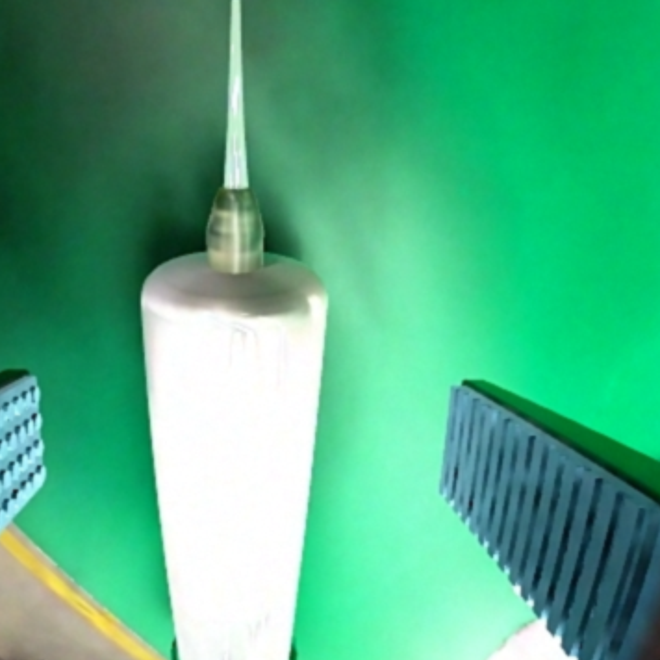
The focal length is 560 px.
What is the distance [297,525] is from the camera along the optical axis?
0.484ft

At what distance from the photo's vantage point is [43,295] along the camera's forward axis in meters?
0.146

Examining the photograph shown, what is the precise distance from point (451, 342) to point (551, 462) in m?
0.103

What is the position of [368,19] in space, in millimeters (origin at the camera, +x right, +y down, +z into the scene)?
(11, -77, 126)

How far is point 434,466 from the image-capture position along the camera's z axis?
0.628 ft

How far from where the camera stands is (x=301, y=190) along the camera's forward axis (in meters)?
0.144

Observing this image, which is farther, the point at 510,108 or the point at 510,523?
the point at 510,108

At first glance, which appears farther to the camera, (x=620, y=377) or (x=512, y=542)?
(x=620, y=377)

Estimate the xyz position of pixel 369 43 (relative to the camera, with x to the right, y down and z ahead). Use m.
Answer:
(0.011, -0.072, 0.129)

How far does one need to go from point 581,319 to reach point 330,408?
0.285ft

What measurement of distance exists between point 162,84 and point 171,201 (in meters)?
0.031

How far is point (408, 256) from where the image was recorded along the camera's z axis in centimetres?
15.6

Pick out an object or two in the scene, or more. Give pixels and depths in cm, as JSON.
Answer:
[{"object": "white squeeze bottle", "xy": [225, 599], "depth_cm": 14.5}]

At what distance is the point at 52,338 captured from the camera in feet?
0.499

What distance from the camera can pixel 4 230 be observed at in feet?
0.446

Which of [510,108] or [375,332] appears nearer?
[510,108]

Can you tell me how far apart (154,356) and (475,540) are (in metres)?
0.157

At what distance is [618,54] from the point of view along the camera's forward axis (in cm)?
13.5
